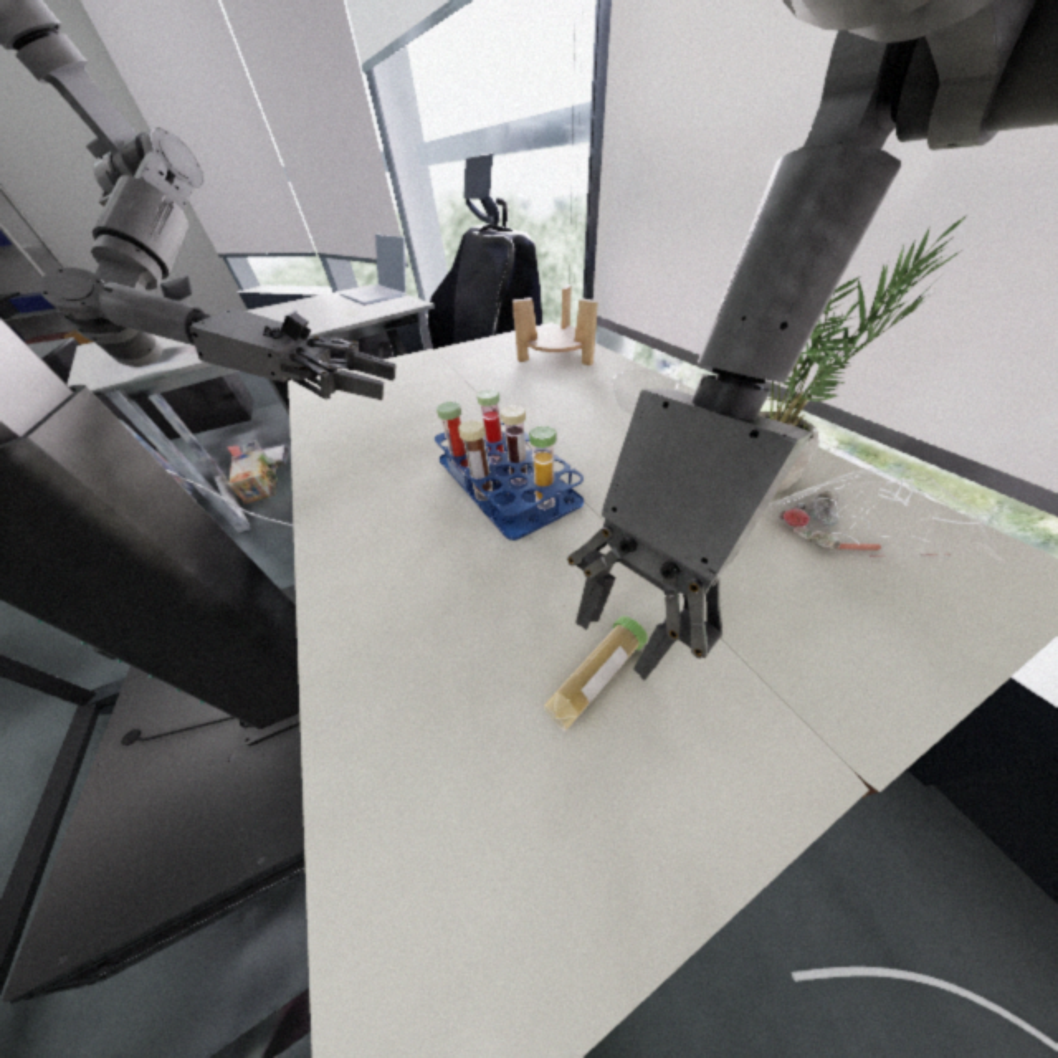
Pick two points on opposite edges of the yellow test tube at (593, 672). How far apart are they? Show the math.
Real size ~ 10.8 cm
Endpoints: (553, 720), (629, 631)
Apparent size = sqrt((629 - 553)**2 + (720 - 631)**2) = 117 px
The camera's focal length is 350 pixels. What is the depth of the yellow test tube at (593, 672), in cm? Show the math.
Depth = focal length * real size / apparent size = 350 * 10.8 / 117 = 32.3 cm
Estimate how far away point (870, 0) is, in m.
0.069
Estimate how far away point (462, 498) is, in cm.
54.5
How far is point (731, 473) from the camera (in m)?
0.197
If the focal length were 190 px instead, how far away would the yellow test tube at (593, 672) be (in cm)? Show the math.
Depth = focal length * real size / apparent size = 190 * 10.8 / 117 = 17.5 cm
